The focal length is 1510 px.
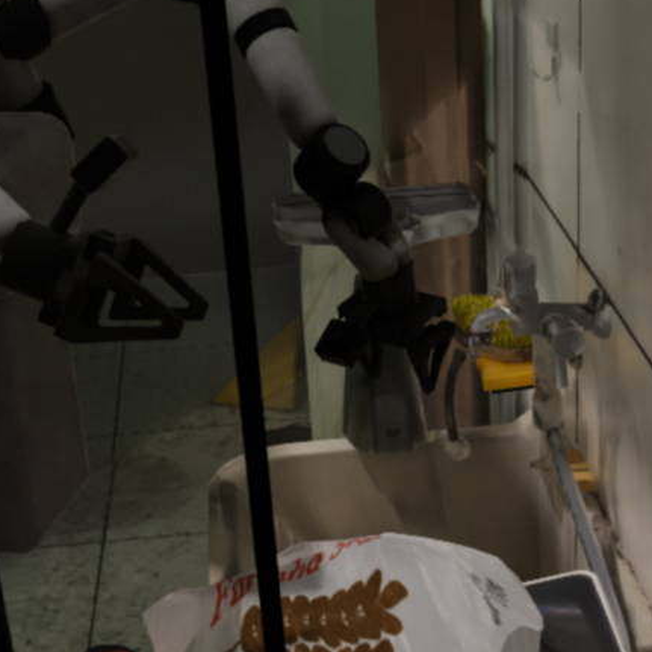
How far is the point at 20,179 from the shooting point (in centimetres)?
137.4

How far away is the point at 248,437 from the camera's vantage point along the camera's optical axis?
0.261 metres

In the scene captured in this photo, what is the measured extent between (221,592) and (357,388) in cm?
61.4

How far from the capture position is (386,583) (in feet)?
3.768

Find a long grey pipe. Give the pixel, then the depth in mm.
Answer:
[551,433], 1550 mm

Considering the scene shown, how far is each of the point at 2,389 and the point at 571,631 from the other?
58.2cm

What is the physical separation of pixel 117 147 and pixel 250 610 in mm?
371

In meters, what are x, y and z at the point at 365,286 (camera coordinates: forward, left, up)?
(1.564, -0.041, 0.040)

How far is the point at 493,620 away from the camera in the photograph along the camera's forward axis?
1098 mm

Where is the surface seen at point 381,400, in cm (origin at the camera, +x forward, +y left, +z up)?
(177.9, -6.6, -8.8)

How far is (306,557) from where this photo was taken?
122.2 centimetres

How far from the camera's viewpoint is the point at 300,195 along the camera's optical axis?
1.845 m

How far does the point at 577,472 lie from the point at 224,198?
144.1 centimetres

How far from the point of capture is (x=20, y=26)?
1495mm

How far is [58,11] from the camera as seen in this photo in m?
1.523
